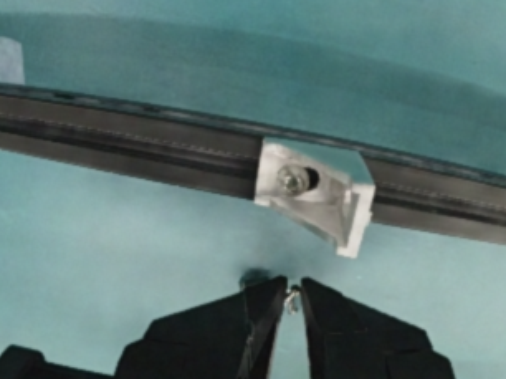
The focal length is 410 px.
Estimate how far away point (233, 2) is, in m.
0.134
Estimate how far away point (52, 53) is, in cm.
14.1
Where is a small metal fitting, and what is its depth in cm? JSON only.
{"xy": [324, 215], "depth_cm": 10.9}
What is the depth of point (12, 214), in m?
0.166
